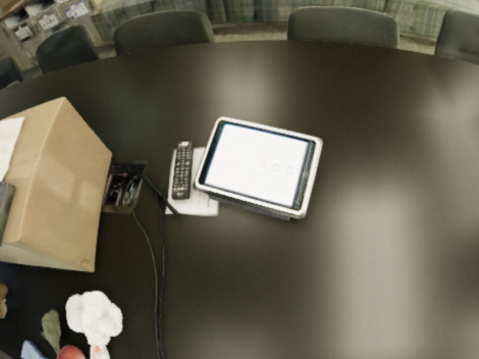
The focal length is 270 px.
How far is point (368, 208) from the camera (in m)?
0.63
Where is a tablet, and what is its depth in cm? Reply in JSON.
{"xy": [243, 171], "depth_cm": 63.0}
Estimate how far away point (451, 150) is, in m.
0.70
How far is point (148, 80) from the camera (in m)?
0.86
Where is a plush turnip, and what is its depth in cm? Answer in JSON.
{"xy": [51, 322], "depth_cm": 45.4}
